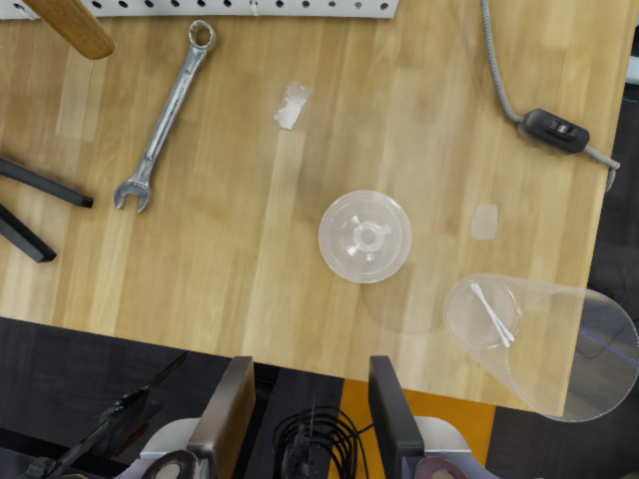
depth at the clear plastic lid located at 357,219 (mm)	241
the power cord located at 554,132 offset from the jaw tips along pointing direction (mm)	165
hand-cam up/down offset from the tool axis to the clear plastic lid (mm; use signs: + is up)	+52
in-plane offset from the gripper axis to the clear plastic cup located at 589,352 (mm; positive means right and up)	(+209, -45)
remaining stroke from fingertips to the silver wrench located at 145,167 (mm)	173
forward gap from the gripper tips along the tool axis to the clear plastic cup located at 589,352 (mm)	85
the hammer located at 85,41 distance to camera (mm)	192
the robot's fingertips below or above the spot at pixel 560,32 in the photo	below
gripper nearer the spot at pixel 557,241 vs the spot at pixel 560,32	spot at pixel 557,241
